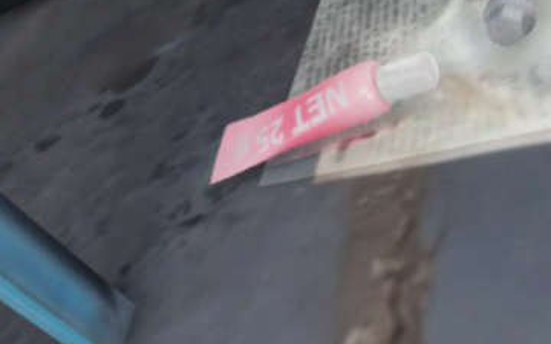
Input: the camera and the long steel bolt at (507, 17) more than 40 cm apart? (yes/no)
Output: no
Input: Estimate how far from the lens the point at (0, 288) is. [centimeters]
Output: 18.4
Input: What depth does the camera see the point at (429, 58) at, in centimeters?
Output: 20.3
